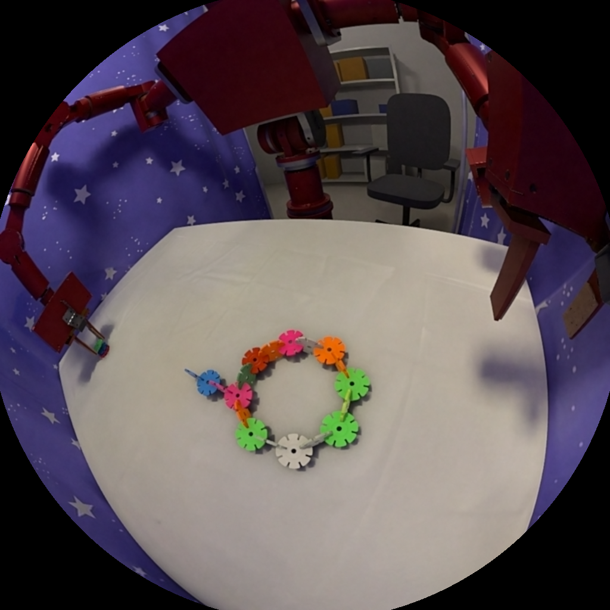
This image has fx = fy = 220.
For the log: distance between point (260, 257) and point (485, 462)? [centimetres] Just the number.
44.6

Looking at this photo, is point (310, 481) or point (260, 257) farther from where the picture was taken?
point (260, 257)

Nearer to camera: point (288, 123), or point (153, 416)?
point (153, 416)

